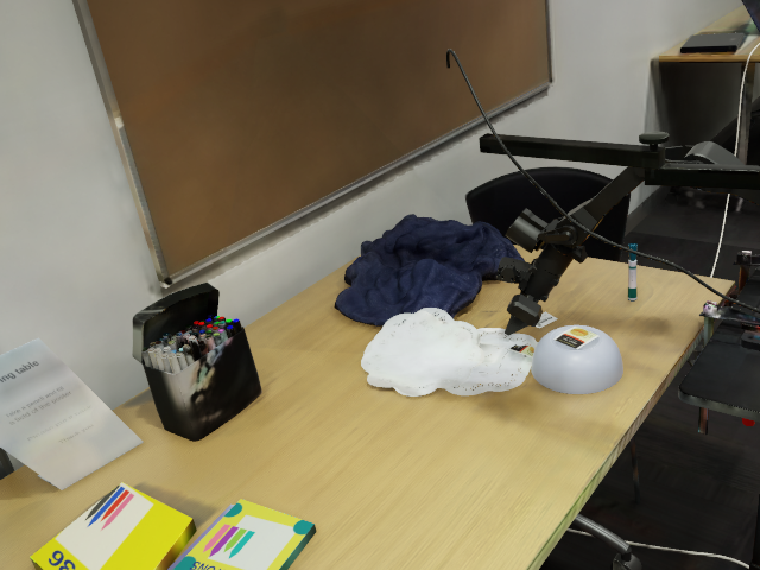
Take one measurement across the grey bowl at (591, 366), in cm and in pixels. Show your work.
True span ≈ 16.3 cm
Opposite edges: (532, 359), (621, 359)
Apparent span = 621 - 532 = 89 px
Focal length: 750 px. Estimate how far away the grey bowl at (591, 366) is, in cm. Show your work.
Distance = focal length × true span / apparent span = 750 × 16.3 / 89 = 137.4 cm
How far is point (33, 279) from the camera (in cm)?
140.6
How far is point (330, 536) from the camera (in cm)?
113.6
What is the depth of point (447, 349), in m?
1.556
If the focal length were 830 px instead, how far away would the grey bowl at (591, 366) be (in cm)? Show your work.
Distance = focal length × true span / apparent span = 830 × 16.3 / 89 = 152.0 cm
